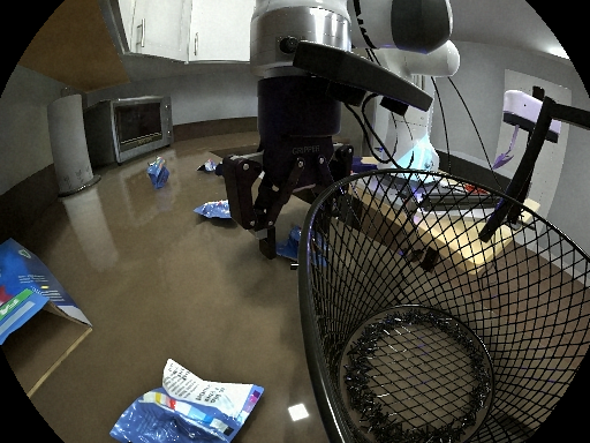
Prompt: Please estimate how far the wrapper located at [157, 170] lies from the black mesh basket located at [320, 369]. Give it in centimeters.
Response: approx. 49.6 cm

Prompt: Please estimate how far the paper towel holder located at [93, 180] lies from the toaster oven located at [150, 115]. Give it in centimeters.
Response: approx. 46.9 cm

Prompt: Please estimate how far the white paper towel roll located at [70, 137] lies from pixel [287, 382]. Give it in centimeters.
Response: approx. 78.5 cm

Prompt: Please estimate how far pixel [371, 419] lies from pixel [171, 402]. Give it in centimeters.
Response: approx. 10.9 cm

